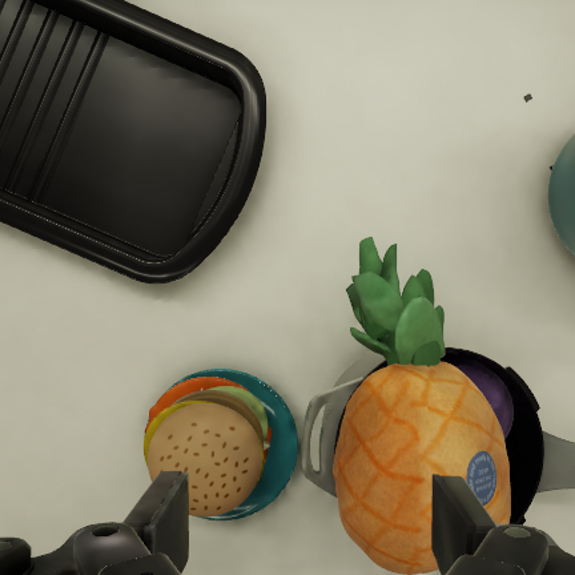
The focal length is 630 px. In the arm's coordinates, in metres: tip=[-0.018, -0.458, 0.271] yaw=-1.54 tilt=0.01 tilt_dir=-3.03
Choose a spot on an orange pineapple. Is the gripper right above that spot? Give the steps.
Orange pineapple: pixel (393, 435)
Where the gripper would land: (312, 365)
Error right in the image ≈ 0.036 m
Error up in the image ≈ -0.007 m
Image right, in the arm's axes = (cos(yaw), sin(yaw)) = (cos(-1.54), sin(-1.54)) = (0.031, -1.000)
Image up, in the arm's axes = (-sin(yaw), cos(yaw)) = (1.000, 0.031)
Move = error right × image right + error up × image up = 0.036 × (0.031, -1.000) + (-0.007) × (1.000, 0.031) = (-0.006, -0.036) m
Target = tip + move = (-0.018, -0.458) + (-0.006, -0.036) = (-0.024, -0.494) m
Distance to move = √((-0.006)² + (-0.036)²) = 0.036 m
Lined up (within 0.02 m)? 0.036 ≥ 0.02, so no
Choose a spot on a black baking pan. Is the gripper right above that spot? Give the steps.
Black baking pan: pixel (163, 145)
Where the gripper would land: (312, 365)
Error right in the image ≈ -0.097 m
Error up in the image ≈ 0.143 m
Image right, in the arm's axes = (cos(yaw), sin(yaw)) = (cos(-1.54), sin(-1.54)) = (0.031, -1.000)
Image up, in the arm's axes = (-sin(yaw), cos(yaw)) = (1.000, 0.031)
Move = error right × image right + error up × image up = -0.097 × (0.031, -1.000) + 0.143 × (1.000, 0.031) = (0.140, 0.101) m
Target = tip + move = (-0.018, -0.458) + (0.140, 0.101) = (0.122, -0.357) m
Distance to move = √(0.140² + 0.101²) = 0.173 m
Lined up (within 0.02 m)? 0.173 ≥ 0.02, so no
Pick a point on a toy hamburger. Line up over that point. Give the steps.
Toy hamburger: pixel (224, 471)
Where the gripper would land: (312, 365)
Error right in the image ≈ -0.049 m
Error up in the image ≈ -0.050 m
Image right, in the arm's axes = (cos(yaw), sin(yaw)) = (cos(-1.54), sin(-1.54)) = (0.031, -1.000)
Image up, in the arm's axes = (-sin(yaw), cos(yaw)) = (1.000, 0.031)
Move = error right × image right + error up × image up = -0.049 × (0.031, -1.000) + (-0.050) × (1.000, 0.031) = (-0.052, 0.047) m
Target = tip + move = (-0.018, -0.458) + (-0.052, 0.047) = (-0.070, -0.411) m
Distance to move = √((-0.052)² + 0.047²) = 0.070 m
Lined up to begin with (within 0.02 m)? 0.070 ≥ 0.02, so no
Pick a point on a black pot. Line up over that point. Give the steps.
Black pot: pixel (527, 462)
Where the gripper would land: (312, 365)
Error right in the image ≈ 0.121 m
Error up in the image ≈ -0.044 m
Image right, in the arm's axes = (cos(yaw), sin(yaw)) = (cos(-1.54), sin(-1.54)) = (0.031, -1.000)
Image up, in the arm's axes = (-sin(yaw), cos(yaw)) = (1.000, 0.031)
Move = error right × image right + error up × image up = 0.121 × (0.031, -1.000) + (-0.044) × (1.000, 0.031) = (-0.040, -0.122) m
Target = tip + move = (-0.018, -0.458) + (-0.040, -0.122) = (-0.058, -0.580) m
Distance to move = √((-0.040)² + (-0.122)²) = 0.128 m
Lined up to begin with (within 0.02 m)? 0.128 ≥ 0.02, so no
